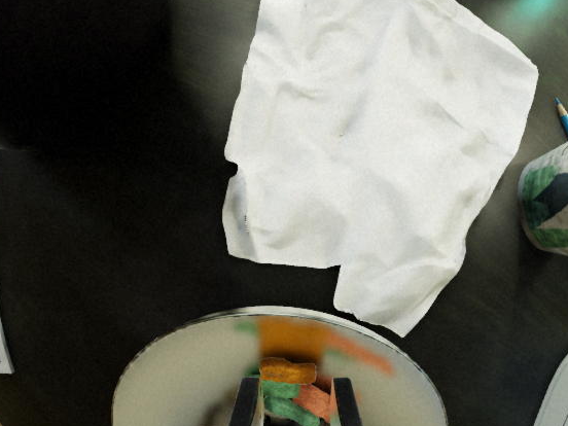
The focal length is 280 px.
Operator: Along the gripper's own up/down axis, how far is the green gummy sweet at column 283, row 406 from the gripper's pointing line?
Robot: down 2.5 centimetres
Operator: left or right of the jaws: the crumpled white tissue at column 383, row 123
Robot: right
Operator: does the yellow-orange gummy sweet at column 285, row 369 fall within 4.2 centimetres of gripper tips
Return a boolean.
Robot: true
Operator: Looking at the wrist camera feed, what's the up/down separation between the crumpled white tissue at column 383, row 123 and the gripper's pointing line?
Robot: up 10.6 centimetres
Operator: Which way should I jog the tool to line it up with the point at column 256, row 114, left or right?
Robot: left
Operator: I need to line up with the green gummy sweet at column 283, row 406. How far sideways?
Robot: left 0.6 centimetres
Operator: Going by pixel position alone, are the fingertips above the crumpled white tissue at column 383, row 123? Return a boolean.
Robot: false
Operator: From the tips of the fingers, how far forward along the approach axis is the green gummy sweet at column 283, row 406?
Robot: 1.7 centimetres
